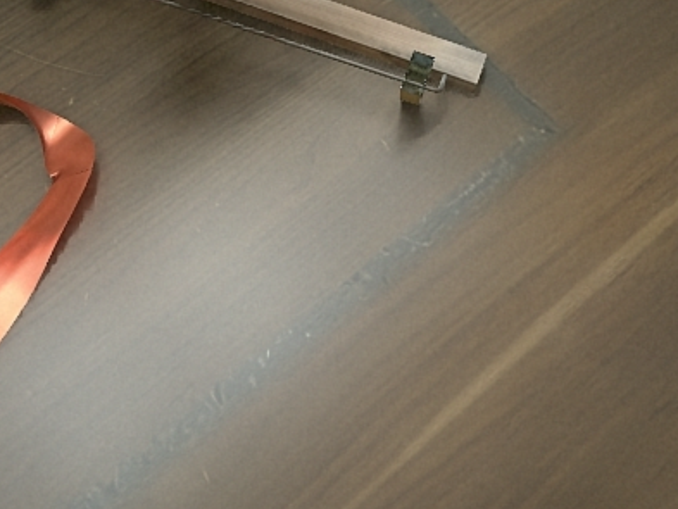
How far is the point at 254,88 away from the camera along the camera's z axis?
681mm

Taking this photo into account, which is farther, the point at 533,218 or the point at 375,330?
the point at 533,218

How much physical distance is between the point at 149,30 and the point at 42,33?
0.074 m

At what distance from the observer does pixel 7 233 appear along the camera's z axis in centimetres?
61.8

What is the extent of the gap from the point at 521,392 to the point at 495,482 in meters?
0.059

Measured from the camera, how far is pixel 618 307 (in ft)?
2.106

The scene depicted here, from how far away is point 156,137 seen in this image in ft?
2.157

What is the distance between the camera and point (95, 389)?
0.583 metres

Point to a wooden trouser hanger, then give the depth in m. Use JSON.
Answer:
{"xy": [459, 71], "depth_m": 0.690}

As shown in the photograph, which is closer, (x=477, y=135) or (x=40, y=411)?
(x=40, y=411)

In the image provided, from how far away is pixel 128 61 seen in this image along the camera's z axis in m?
0.680

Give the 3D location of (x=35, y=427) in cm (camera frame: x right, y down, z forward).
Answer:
(-17.8, 10.1, 57.0)

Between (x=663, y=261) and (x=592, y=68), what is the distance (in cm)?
15.6

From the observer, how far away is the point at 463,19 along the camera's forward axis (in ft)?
2.378

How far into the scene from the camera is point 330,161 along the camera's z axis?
2.179 ft

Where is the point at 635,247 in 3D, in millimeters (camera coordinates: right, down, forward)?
(199, -5, 662)

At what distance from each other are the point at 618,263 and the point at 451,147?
13.7 cm
